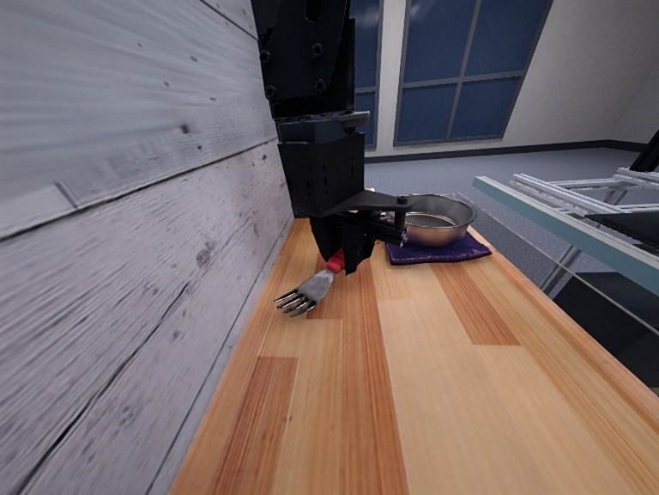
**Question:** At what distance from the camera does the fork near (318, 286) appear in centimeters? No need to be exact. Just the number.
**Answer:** 16

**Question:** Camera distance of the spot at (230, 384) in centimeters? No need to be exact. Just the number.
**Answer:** 13

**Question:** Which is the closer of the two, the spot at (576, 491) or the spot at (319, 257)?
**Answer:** spot at (576, 491)

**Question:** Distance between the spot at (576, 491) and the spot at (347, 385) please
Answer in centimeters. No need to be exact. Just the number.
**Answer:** 10

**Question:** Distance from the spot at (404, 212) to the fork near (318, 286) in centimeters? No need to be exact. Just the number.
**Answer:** 8

